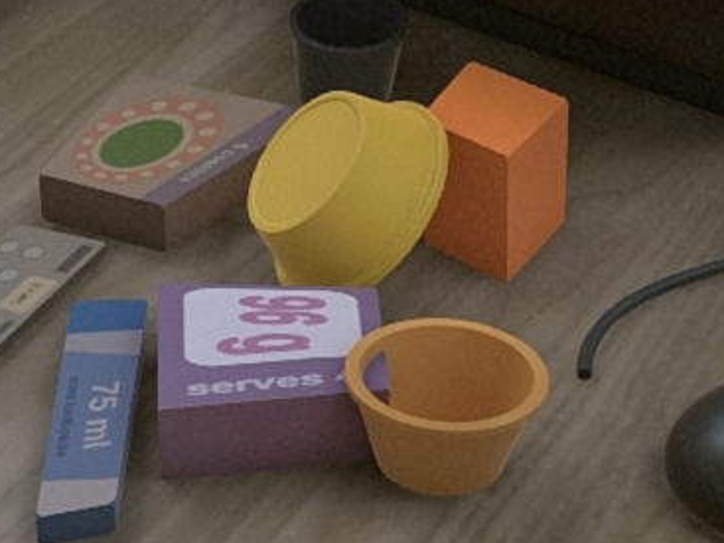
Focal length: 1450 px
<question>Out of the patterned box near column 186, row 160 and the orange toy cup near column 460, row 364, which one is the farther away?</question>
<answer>patterned box</answer>
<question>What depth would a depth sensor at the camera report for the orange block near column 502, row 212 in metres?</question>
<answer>0.594</answer>
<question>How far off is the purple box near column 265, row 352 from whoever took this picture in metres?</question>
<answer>0.516</answer>
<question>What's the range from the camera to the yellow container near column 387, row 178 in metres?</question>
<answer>0.550</answer>
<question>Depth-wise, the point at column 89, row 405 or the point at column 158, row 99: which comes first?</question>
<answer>point at column 89, row 405</answer>
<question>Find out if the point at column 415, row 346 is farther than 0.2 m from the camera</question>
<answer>yep</answer>
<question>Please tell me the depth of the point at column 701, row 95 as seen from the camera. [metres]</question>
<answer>0.722</answer>
